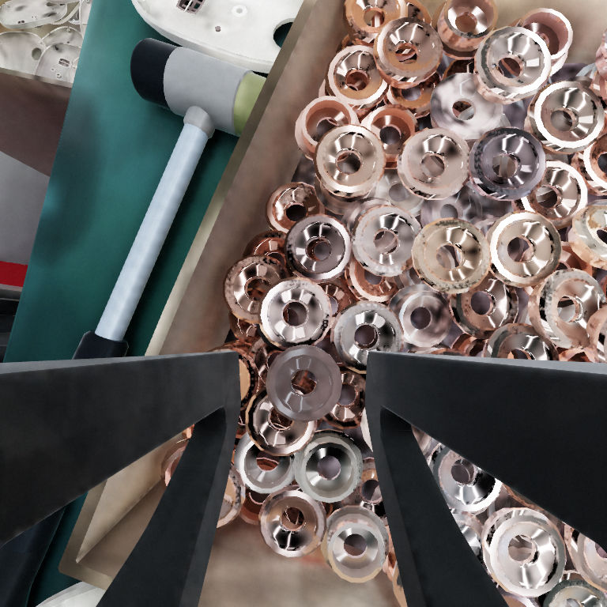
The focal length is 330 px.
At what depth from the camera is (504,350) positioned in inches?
3.56

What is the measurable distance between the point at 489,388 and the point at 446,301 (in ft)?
0.251

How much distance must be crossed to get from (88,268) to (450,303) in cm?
15.9

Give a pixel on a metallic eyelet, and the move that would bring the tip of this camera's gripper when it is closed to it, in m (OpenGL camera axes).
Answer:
[450,229], offset (0.040, 0.038, -0.013)

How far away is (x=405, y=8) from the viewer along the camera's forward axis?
10.8 centimetres

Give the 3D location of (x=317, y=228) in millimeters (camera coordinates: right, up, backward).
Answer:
(4, 23, -101)

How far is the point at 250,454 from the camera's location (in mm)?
103

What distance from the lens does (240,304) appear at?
0.100m

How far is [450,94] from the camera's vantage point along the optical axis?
0.098m

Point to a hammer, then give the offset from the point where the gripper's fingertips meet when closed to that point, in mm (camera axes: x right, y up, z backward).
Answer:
(160,81), offset (-61, 112, -64)

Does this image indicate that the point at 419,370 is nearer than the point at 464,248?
Yes

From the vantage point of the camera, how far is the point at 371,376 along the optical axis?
0.071 metres

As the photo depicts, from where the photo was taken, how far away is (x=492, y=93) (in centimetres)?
9.2

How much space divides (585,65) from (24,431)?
6.76 inches

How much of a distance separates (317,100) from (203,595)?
14.0 cm

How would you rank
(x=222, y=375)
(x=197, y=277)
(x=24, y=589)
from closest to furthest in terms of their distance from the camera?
1. (x=222, y=375)
2. (x=197, y=277)
3. (x=24, y=589)

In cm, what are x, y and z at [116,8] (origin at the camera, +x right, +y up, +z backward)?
(-9.5, 15.0, -16.9)

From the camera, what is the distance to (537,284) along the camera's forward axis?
0.091 m

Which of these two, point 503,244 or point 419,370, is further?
point 503,244

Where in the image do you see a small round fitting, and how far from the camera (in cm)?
[320, 363], 9.3 cm
